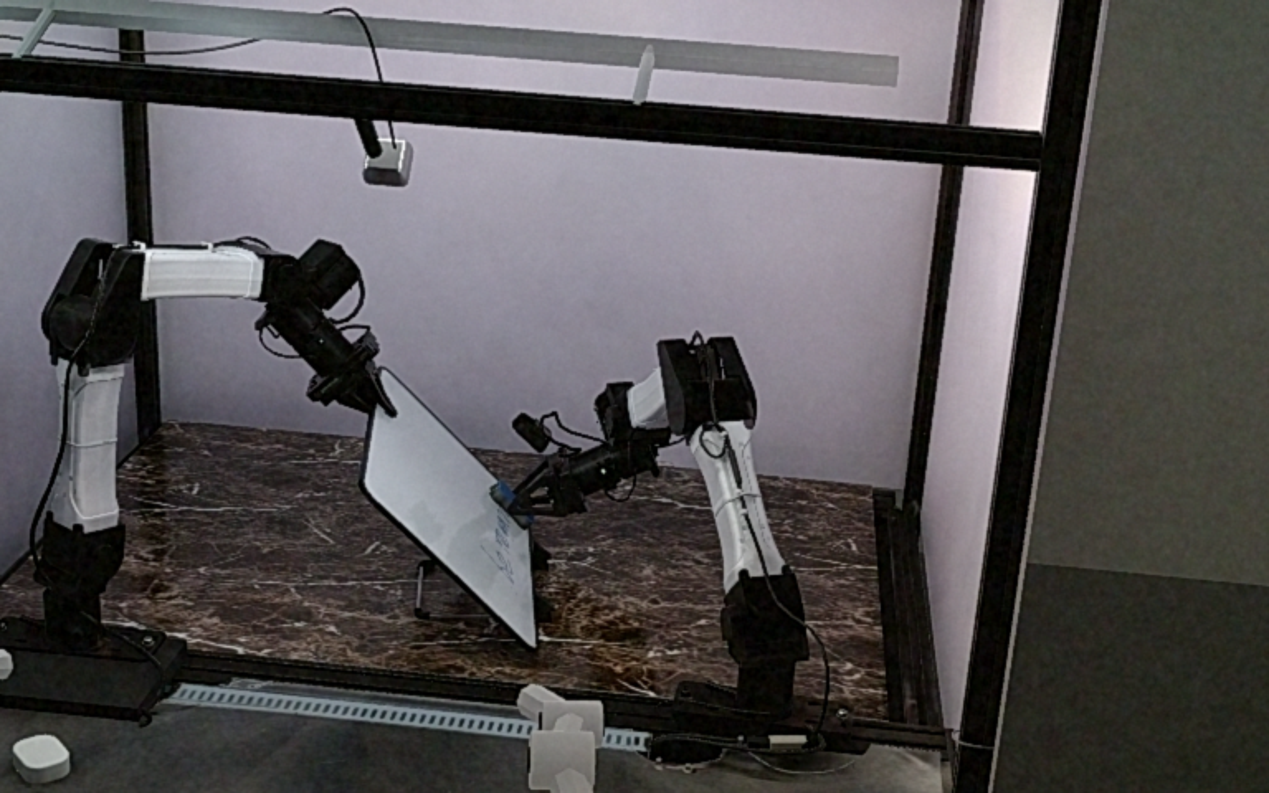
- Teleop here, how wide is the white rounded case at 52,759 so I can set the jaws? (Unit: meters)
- 0.06 m.
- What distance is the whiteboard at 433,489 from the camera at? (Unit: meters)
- 2.17 m.
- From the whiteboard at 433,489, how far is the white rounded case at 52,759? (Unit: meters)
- 0.57 m.
